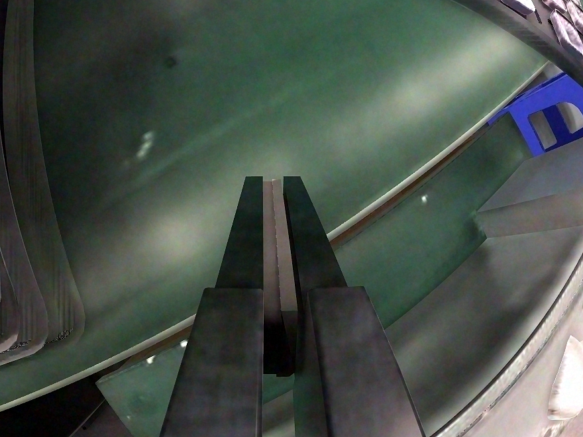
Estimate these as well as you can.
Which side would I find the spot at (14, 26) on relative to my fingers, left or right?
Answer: Left.
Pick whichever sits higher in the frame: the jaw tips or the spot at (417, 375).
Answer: The jaw tips.
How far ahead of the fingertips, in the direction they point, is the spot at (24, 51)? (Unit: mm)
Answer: Approximately 70 mm.
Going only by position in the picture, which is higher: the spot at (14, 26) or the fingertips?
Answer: The spot at (14, 26).
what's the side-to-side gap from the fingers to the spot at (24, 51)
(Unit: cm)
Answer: Left 12.7 cm.
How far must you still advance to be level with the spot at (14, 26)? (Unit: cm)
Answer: Approximately 7.0 cm.
